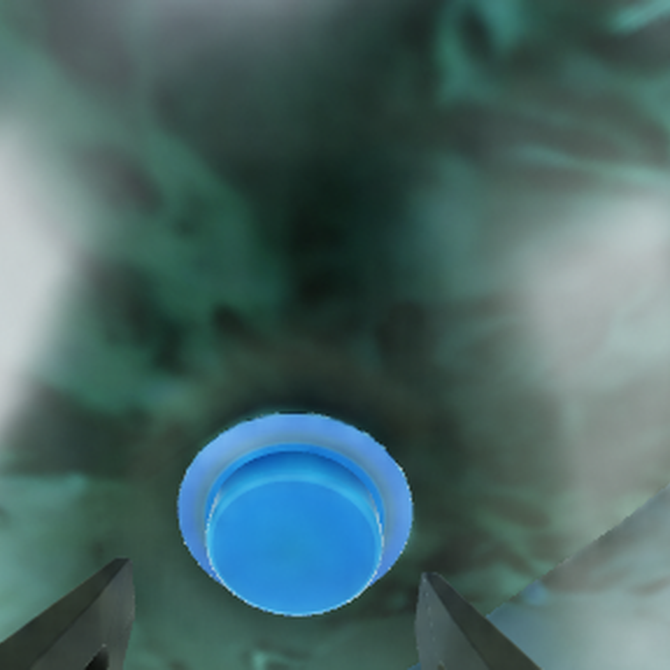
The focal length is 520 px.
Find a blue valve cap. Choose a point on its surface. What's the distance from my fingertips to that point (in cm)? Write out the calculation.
Where the fingertips would meet: pixel (274, 591), depth ~ 10.1 cm
Blue valve cap: pixel (305, 508), depth ~ 10.3 cm
Forward = object depth - fingertip depth = 10.3 - 10.1 = 0.2 cm
Right of the fingertips ~ 0.6 cm
Down from the fingertips ~ -1.6 cm
Total distance = sqrt(forward**2 + right**2 + down**2) = sqrt(0.2**2 + 0.6**2 + (-1.6)**2) = 1.7 cm
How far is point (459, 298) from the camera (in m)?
0.092
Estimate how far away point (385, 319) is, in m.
0.095
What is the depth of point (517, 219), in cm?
8.4
